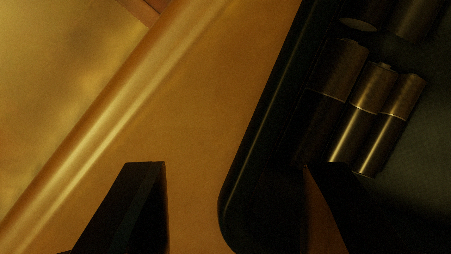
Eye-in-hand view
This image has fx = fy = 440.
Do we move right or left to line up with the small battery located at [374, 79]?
right
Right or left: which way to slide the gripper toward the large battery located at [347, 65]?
right
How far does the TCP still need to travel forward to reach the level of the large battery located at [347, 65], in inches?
3.1
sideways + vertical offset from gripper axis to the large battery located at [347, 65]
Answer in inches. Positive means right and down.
1.6, -0.5
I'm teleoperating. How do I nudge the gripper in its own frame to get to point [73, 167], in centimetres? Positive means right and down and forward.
-6.3, 2.9, 9.4
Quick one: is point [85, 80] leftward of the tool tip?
yes
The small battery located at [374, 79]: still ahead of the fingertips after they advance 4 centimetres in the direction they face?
yes
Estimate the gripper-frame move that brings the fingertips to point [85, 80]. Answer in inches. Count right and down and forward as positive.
-4.2, 1.0, 10.1
